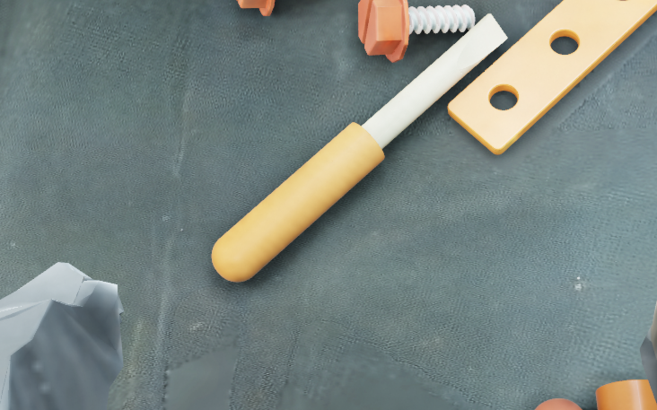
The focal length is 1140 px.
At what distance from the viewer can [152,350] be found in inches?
17.49

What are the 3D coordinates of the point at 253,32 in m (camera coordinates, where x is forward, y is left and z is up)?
(0.499, 0.033, 0.075)

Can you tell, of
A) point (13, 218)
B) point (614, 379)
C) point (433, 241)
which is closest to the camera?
point (614, 379)

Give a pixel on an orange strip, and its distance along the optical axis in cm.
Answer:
(533,83), 46.0 cm

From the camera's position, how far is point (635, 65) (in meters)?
0.46

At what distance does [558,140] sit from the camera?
45.5 centimetres

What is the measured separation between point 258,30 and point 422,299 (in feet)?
0.47

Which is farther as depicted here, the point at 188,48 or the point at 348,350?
the point at 188,48

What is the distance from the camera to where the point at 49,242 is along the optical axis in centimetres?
47.1

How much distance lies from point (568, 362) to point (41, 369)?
343 millimetres

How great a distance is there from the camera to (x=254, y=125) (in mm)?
479

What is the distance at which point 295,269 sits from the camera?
0.45m

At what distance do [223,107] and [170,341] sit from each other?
0.10 metres

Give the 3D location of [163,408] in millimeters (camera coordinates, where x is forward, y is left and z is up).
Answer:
(434, 62, -77)

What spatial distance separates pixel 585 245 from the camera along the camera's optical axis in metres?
0.43

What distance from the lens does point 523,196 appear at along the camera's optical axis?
44.7 cm

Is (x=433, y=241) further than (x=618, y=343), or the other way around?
(x=433, y=241)

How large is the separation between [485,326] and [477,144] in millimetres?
77
